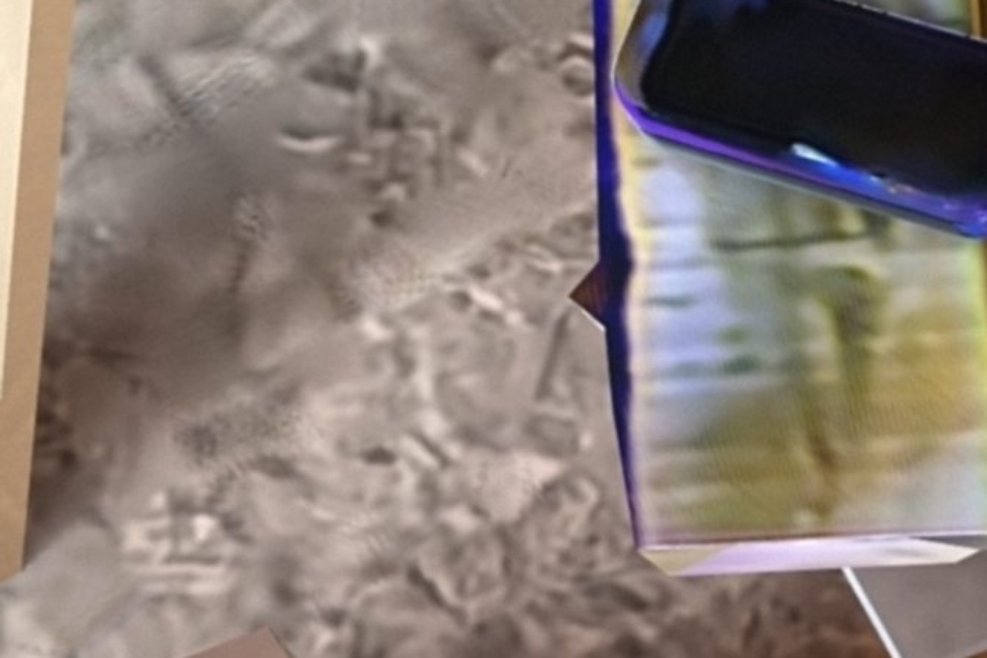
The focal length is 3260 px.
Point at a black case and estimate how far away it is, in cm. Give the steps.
Location: (927, 90)
Endpoints: (804, 190), (858, 4)
Size in pixels = √((858 − 804)² + (190 − 4)²) = 194 px
True size ≈ 5.6 cm
Distance = focal length × true size / size in pixels = 3260 × 5.6 / 194 = 94.1 cm
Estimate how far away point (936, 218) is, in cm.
93.6
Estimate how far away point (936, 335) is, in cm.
93.8
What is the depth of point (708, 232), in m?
0.95
